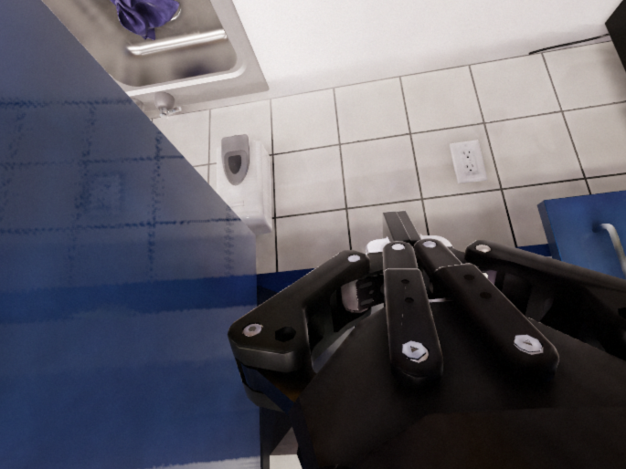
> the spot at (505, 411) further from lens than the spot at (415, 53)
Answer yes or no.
No.
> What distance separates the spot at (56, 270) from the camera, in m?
Roughly 0.135 meters.
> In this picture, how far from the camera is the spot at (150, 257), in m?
I'd estimate 0.202 meters.
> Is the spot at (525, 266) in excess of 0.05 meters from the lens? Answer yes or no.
Yes.
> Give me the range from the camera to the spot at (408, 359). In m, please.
0.070 meters, roughly.
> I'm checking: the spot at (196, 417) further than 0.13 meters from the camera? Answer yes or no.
Yes.
